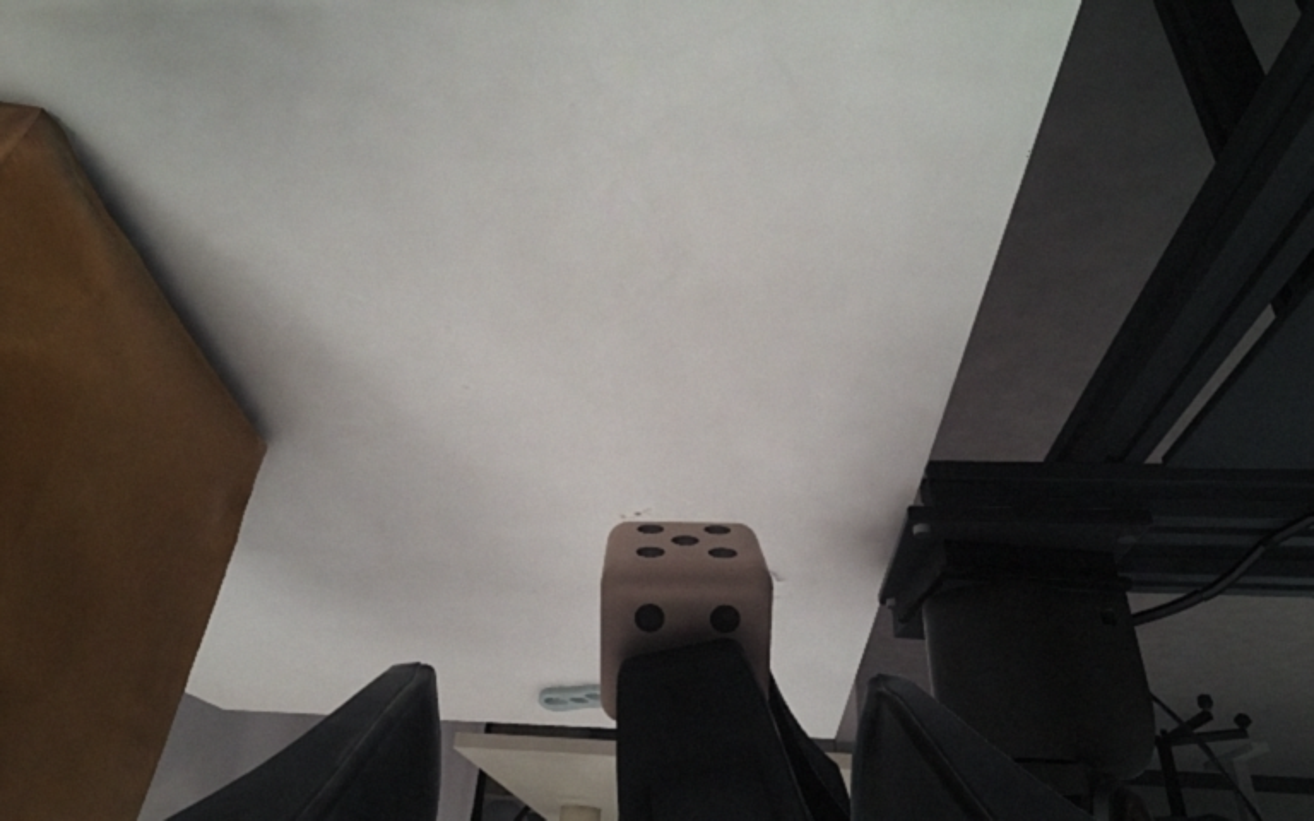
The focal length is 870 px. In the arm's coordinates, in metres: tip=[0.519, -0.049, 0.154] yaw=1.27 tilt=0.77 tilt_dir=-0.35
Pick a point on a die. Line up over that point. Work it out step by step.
Die: pixel (656, 563)
Spot straight below the gripper: above the picture
Offset right in the picture ≈ 0.000 m
Offset up in the picture ≈ -0.018 m
Picture right, in the arm's axes = (cos(yaw), sin(yaw)) = (cos(1.27), sin(1.27)) = (0.296, 0.955)
Picture up, in the arm's axes = (-sin(yaw), cos(yaw)) = (-0.955, 0.296)
Move = offset right × picture right + offset up × picture up = 0.000 × (0.296, 0.955) + (-0.018) × (-0.955, 0.296) = (0.017, -0.005) m
Goal = tip + move = (0.519, -0.049) + (0.017, -0.005) = (0.536, -0.054) m
Distance to move = √(0.017² + (-0.005)²) = 0.018 m
Lined up to begin with (within 0.02 m)? 0.018 < 0.02, so yes
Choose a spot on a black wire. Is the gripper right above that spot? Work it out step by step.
Black wire: pixel (1294, 525)
Spot straight below the gripper: above the picture
Offset right in the picture ≈ 0.298 m
Offset up in the picture ≈ -0.243 m
Picture right, in the arm's axes = (cos(yaw), sin(yaw)) = (cos(1.27), sin(1.27)) = (0.296, 0.955)
Picture up, in the arm's axes = (-sin(yaw), cos(yaw)) = (-0.955, 0.296)
Move = offset right × picture right + offset up × picture up = 0.298 × (0.296, 0.955) + (-0.243) × (-0.955, 0.296) = (0.320, 0.213) m
Goal = tip + move = (0.519, -0.049) + (0.320, 0.213) = (0.839, 0.164) m
Distance to move = √(0.320² + 0.213²) = 0.384 m
Lined up (within 0.02 m)? 0.384 ≥ 0.02, so no
